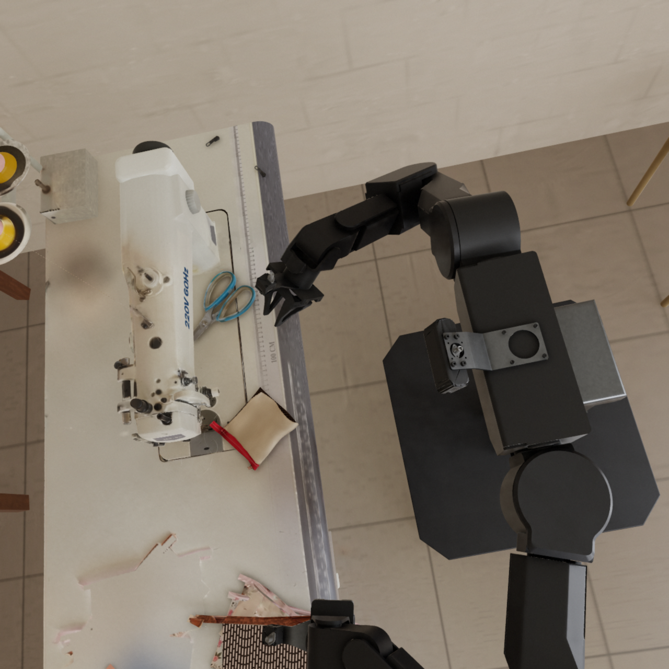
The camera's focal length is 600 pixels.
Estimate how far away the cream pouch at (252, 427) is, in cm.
114.2
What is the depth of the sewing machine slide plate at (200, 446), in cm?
118.2
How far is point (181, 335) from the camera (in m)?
1.014
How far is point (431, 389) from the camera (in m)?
1.648
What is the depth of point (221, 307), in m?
1.228
